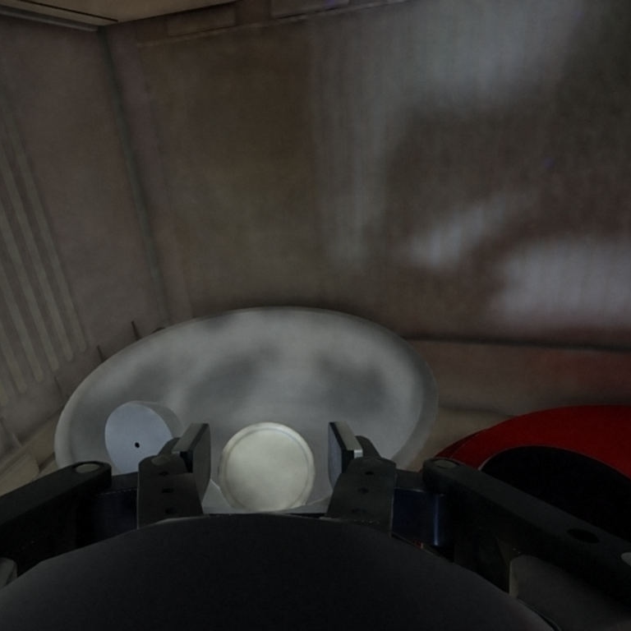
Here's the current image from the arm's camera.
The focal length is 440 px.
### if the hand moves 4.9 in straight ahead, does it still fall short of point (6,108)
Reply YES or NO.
NO.

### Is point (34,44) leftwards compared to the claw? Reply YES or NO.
YES.

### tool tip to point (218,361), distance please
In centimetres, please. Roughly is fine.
Roughly 15 cm.

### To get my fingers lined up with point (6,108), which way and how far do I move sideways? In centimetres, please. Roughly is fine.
Left: 13 cm.

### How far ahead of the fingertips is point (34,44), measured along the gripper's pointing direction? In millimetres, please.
Roughly 64 mm.

